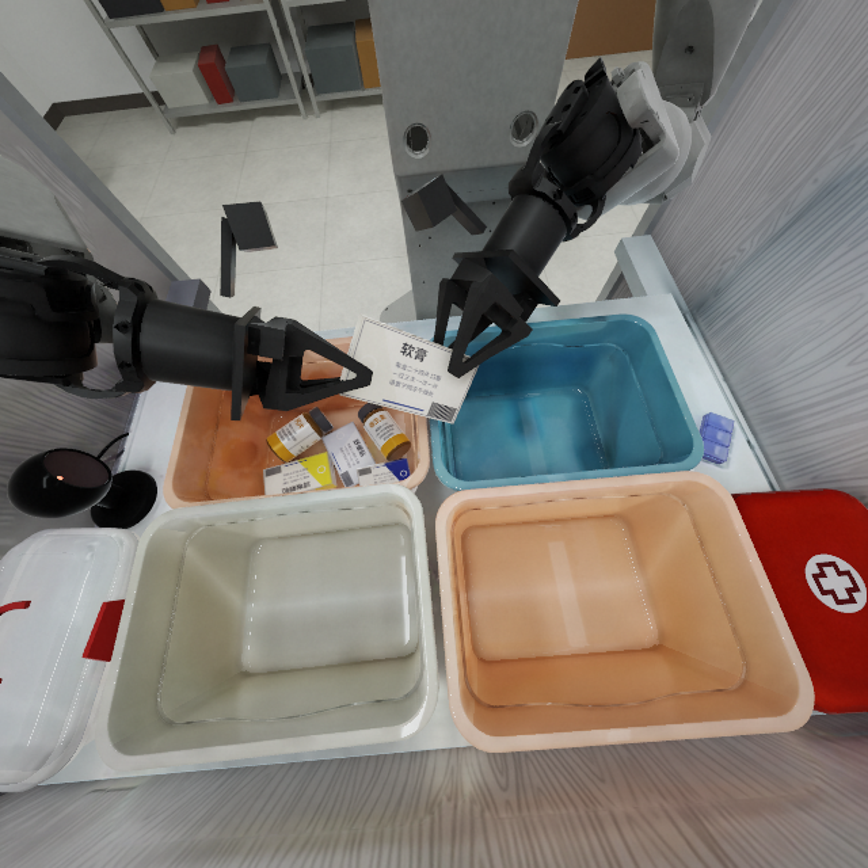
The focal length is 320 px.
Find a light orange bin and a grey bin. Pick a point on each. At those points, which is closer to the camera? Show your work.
Light orange bin: pixel (691, 593), depth ≈ 38.3 cm
Grey bin: pixel (316, 605), depth ≈ 47.3 cm
Depths: 38.3 < 47.3
Closer: light orange bin
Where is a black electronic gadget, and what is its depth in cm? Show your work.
Location: (122, 507)
Edges: (78, 512), (87, 453)
Span in the image = √((87 − 78)² + (512 − 453)²) = 60 px
True span ≈ 9.0 cm
Distance from the camera = focal length × true span ÷ span in the image = 320 × 9.0 ÷ 60 = 48.0 cm
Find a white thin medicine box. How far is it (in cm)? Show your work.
Location: (414, 364)
Edges: (398, 409), (419, 336)
Span in the image = √((419 − 398)² + (409 − 336)²) = 76 px
True span ≈ 7.1 cm
Distance from the camera = focal length × true span ÷ span in the image = 320 × 7.1 ÷ 76 = 29.9 cm
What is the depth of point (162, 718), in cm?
33.0
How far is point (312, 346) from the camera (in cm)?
24.1
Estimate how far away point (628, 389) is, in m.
0.472
